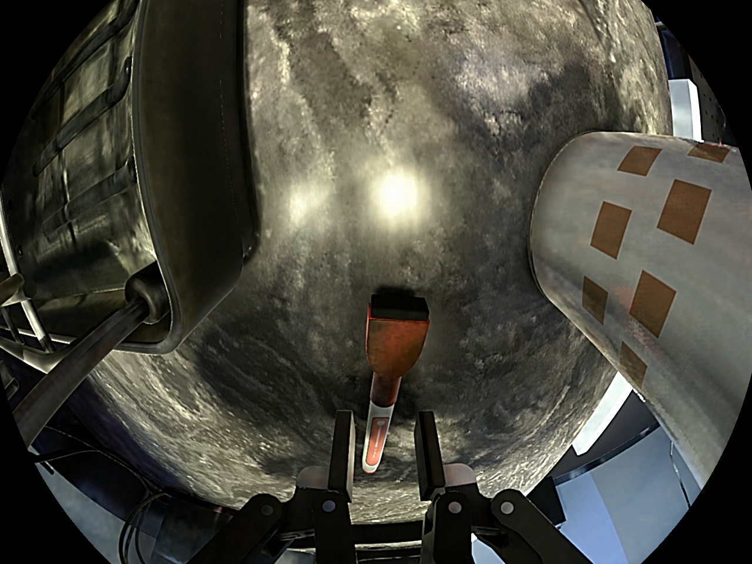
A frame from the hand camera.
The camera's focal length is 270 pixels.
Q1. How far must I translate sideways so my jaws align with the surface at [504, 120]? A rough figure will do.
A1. 3 centimeters to the right.

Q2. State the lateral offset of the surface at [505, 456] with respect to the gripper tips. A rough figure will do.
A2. 9 centimeters to the right.

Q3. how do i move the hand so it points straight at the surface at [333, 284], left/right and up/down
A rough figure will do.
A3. 2 centimeters to the left, then 7 centimeters up.

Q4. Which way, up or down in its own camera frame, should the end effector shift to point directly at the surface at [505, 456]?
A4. Down.

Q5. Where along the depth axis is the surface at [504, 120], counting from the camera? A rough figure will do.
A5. Approximately 6 centimeters.

